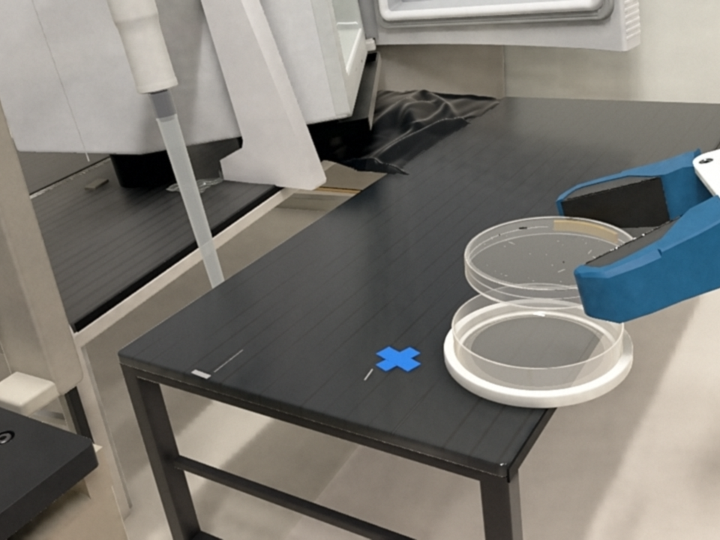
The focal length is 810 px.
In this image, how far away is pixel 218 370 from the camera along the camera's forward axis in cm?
43.3

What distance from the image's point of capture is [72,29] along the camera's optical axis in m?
0.67

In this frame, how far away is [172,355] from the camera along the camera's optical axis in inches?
17.79

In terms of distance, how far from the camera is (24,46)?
682 millimetres

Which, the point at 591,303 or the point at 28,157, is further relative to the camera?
the point at 28,157

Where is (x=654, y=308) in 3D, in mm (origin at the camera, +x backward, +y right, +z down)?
(-369, 135, 18)

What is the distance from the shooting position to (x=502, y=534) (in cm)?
35.8

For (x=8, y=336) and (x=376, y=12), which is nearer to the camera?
(x=8, y=336)

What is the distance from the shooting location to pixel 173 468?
49.3 centimetres

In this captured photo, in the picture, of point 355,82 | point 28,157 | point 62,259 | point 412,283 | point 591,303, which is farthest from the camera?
point 28,157

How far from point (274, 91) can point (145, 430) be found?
29.4 centimetres

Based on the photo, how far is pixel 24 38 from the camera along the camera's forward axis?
679 millimetres

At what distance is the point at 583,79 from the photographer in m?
0.89

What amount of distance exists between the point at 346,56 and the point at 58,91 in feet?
0.86

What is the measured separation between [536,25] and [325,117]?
0.842ft

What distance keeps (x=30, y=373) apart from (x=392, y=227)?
0.26 meters

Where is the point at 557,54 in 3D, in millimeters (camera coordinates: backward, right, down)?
(-893, 218, -238)

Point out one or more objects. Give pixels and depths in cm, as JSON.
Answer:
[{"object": "petri dish lid", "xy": [510, 265], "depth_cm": 41.2}, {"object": "pipette controller", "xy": [143, 28], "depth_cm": 51.4}]
